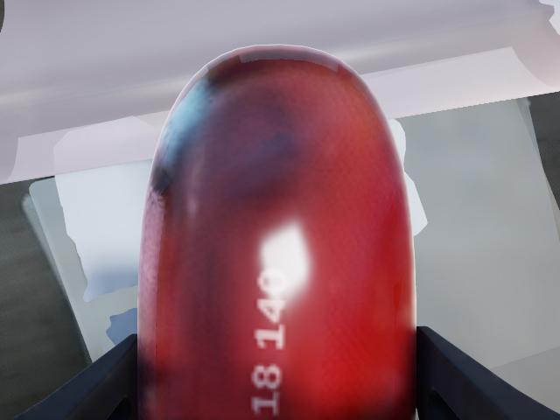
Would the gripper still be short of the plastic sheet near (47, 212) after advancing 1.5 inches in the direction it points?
Yes

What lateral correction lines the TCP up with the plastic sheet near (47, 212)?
Left: 98 millimetres

